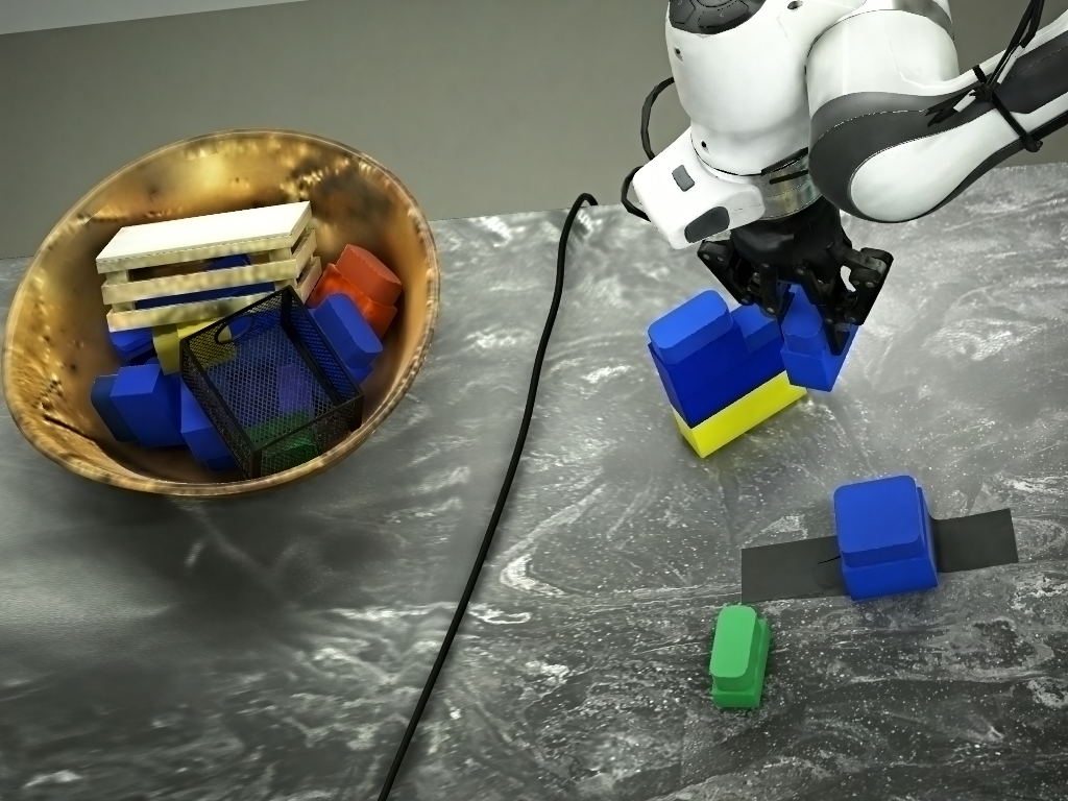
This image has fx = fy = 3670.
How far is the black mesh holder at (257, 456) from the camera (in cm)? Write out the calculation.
Physical size: about 11.1 cm
Edges: (210, 422), (330, 344)
Size in pixels = sqrt((330 - 210)^2 + (422 - 344)^2) = 143 px
Depth = focal length * physical size / size in pixels = 3670 * 11.1 / 143 = 284.9 cm
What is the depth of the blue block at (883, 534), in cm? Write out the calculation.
Physical size: about 8.4 cm
Edges: (874, 479), (893, 594)
Size in pixels = sqrt((893 - 874)^2 + (594 - 479)^2) = 117 px
Depth = focal length * physical size / size in pixels = 3670 * 8.4 / 117 = 263.5 cm
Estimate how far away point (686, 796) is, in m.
2.593
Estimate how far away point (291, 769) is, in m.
2.695
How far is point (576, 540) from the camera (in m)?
2.750
